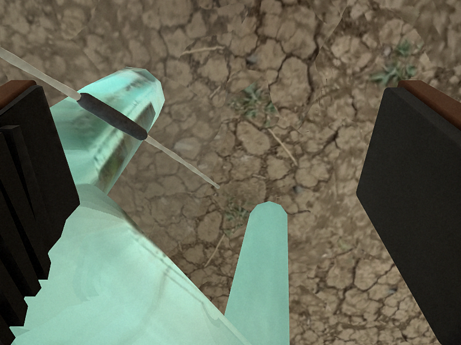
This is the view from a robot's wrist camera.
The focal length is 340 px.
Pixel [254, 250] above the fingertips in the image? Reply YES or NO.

NO

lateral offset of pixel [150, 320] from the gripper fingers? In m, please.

0.039 metres to the left

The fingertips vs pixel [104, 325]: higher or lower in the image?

Higher

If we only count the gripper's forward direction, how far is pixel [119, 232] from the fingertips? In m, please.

Around 0.080 metres

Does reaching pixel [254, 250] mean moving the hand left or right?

Right

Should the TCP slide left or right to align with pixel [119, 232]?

Left

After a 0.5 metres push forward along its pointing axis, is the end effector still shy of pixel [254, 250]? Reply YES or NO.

NO

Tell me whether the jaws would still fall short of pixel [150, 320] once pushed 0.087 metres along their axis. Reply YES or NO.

NO

